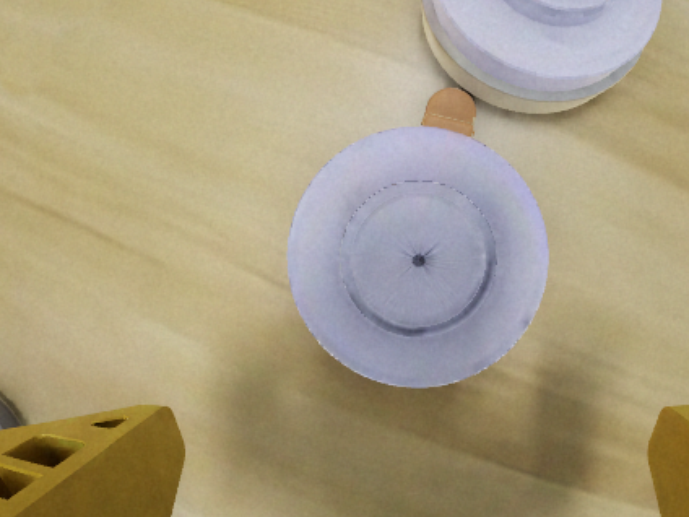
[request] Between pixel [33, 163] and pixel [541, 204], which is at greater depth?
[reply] pixel [33, 163]
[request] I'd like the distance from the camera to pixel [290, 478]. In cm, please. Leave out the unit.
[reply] 20.8
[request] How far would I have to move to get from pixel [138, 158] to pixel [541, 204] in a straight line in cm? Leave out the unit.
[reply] 16.8
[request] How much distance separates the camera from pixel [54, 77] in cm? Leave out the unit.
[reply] 21.8
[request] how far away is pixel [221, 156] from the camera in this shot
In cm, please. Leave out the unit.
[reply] 20.7
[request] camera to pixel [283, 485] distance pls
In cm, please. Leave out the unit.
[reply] 20.8
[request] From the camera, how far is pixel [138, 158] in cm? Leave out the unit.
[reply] 21.2
